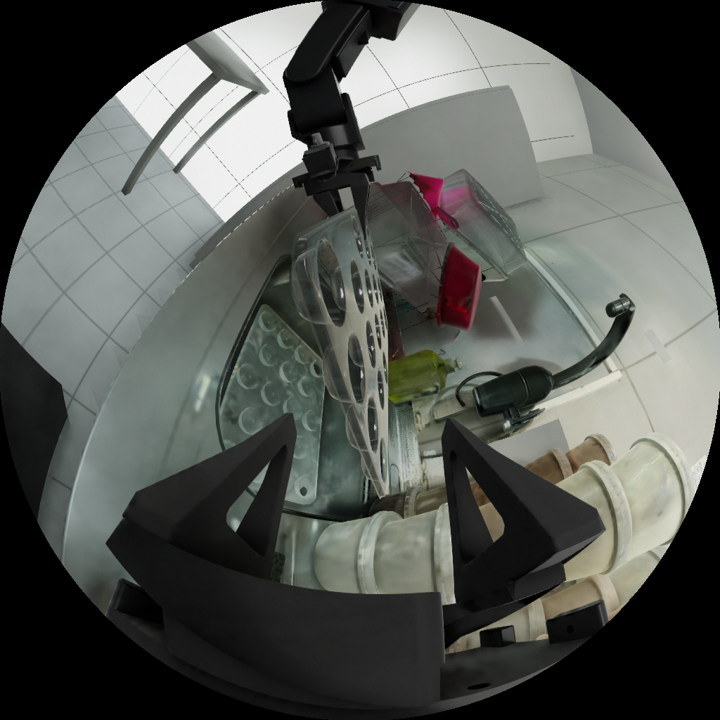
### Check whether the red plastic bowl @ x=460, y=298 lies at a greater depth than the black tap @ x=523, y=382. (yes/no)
Yes

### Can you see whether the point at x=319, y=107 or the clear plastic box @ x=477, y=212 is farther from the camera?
The clear plastic box @ x=477, y=212

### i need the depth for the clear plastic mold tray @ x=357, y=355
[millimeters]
178mm

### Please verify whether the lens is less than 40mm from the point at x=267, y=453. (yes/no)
No

